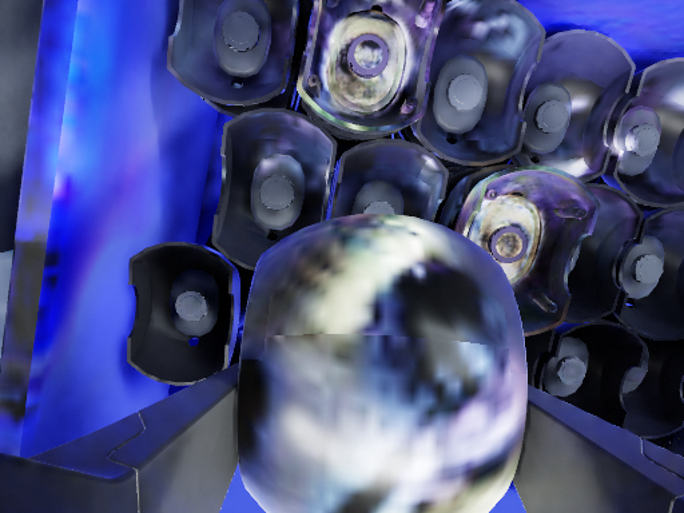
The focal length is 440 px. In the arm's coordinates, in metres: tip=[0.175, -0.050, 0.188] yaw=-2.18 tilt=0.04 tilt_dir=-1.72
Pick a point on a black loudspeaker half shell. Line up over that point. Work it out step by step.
Black loudspeaker half shell: pixel (266, 144)
Going straight down, the gripper lands at: (344, 259)
Offset right in the image ~ -0.048 m
Offset up in the image ~ 0.064 m
Image right, in the arm's axes = (cos(yaw), sin(yaw)) = (cos(-2.18), sin(-2.18)) = (-0.572, -0.820)
Image up, in the arm's axes = (-sin(yaw), cos(yaw)) = (0.820, -0.572)
Move = offset right * image right + offset up * image up = -0.048 * (-0.572, -0.820) + 0.064 * (0.820, -0.572) = (0.080, 0.003) m
Goal = tip + move = (0.175, -0.050) + (0.080, 0.003) = (0.255, -0.047) m
Length of the move = sqrt(0.080**2 + 0.003**2) = 0.080 m
Already lined up (within 0.02 m)? 0.080 >= 0.02, so no
